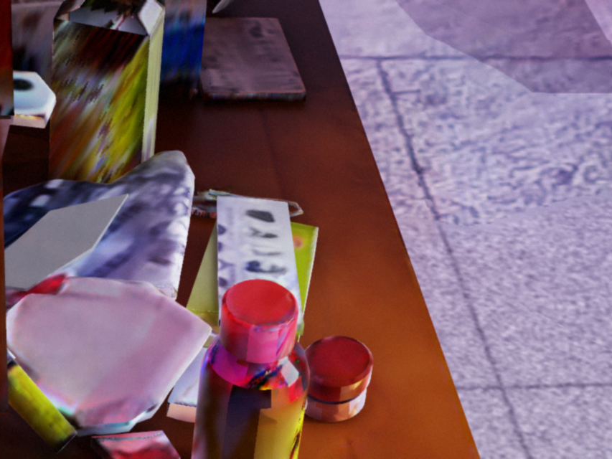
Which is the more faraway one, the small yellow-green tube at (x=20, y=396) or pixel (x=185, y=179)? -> pixel (x=185, y=179)
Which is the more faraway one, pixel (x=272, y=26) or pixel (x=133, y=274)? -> pixel (x=272, y=26)
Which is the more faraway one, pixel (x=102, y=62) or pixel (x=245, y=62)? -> pixel (x=245, y=62)
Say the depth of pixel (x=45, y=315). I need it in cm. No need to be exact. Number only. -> 75
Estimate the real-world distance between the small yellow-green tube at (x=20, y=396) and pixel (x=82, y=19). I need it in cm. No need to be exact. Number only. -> 21
